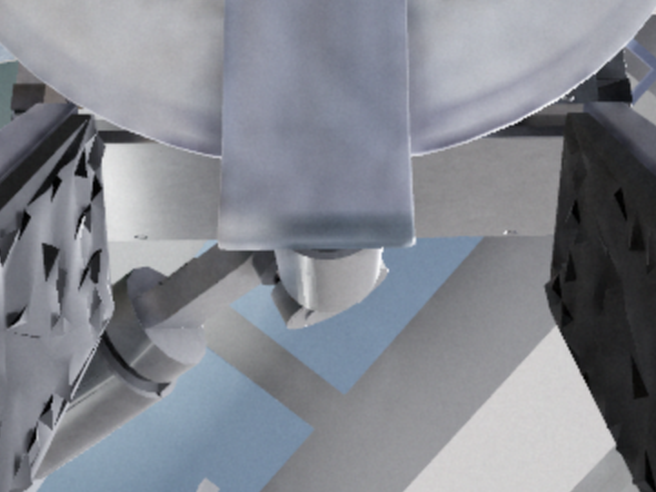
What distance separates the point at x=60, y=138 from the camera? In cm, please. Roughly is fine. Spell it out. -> Eight centimetres
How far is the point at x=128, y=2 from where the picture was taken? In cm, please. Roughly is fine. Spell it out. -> Thirteen centimetres
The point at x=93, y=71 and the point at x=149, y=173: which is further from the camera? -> The point at x=149, y=173
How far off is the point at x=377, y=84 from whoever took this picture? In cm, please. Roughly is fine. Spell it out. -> Twelve centimetres
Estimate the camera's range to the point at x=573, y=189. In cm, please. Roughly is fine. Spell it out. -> Nine centimetres
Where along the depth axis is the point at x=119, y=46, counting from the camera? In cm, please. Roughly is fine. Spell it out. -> Thirteen centimetres
